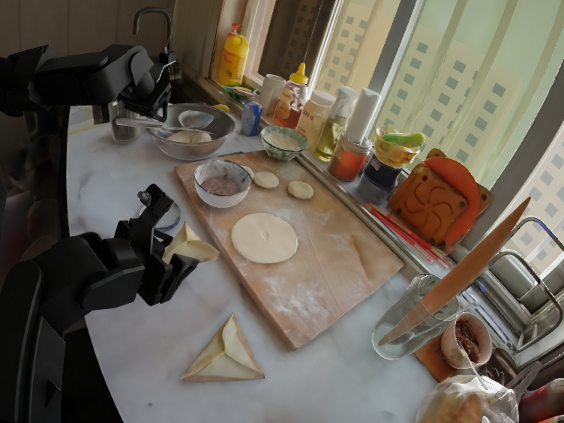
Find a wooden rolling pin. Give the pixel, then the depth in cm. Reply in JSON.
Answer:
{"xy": [469, 271], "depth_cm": 28.9}

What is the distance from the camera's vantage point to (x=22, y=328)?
0.418ft

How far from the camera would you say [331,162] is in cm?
68.2

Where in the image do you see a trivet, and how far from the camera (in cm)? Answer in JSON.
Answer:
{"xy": [435, 198], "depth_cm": 54.0}

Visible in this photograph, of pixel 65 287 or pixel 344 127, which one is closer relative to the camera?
pixel 65 287

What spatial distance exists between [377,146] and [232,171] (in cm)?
32.5

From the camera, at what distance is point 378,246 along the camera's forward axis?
1.829 ft

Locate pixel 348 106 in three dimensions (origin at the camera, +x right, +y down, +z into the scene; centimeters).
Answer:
(16.8, -26.6, 63.6)

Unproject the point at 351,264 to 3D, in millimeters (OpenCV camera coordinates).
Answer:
(134, 102, 502)

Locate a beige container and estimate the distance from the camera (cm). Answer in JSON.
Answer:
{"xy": [316, 121], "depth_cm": 69.7}

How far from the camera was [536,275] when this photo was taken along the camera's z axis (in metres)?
0.33

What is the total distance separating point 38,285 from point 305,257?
1.363 feet

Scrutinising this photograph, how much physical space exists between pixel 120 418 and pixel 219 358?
0.65 meters

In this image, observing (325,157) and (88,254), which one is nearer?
(88,254)

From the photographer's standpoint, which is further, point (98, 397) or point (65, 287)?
point (98, 397)

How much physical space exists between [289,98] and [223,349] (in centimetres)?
69.3

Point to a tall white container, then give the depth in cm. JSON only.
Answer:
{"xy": [366, 106], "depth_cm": 57.1}

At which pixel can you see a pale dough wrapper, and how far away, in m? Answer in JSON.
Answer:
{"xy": [261, 238], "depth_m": 0.491}

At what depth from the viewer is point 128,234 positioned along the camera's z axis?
0.30 metres

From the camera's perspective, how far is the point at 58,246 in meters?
0.21

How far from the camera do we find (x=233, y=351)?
0.34 metres

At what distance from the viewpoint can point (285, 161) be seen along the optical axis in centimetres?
71.0

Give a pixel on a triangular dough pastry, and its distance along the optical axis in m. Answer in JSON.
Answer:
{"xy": [217, 361], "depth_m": 0.315}
